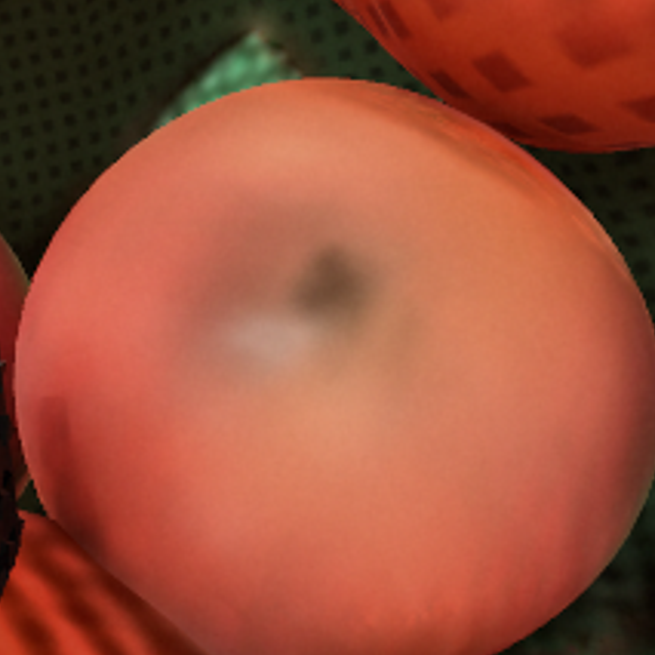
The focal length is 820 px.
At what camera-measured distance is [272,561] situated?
0.270ft

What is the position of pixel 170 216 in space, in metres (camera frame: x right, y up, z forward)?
(-0.018, 0.012, 0.089)

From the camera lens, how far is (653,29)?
7.7 cm

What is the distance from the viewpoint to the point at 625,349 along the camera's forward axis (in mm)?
95

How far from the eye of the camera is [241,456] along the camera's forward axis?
8.0 cm

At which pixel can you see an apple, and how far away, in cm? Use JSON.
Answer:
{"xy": [284, 453], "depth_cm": 8.0}

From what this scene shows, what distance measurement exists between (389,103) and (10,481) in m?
0.062

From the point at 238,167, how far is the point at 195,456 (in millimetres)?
33

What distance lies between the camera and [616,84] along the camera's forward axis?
8.5 centimetres

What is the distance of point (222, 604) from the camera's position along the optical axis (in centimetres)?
8.6

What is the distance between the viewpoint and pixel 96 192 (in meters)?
0.101

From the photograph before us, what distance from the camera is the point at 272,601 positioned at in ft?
0.277

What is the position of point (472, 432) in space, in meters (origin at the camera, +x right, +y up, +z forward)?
(0.014, -0.010, 0.083)
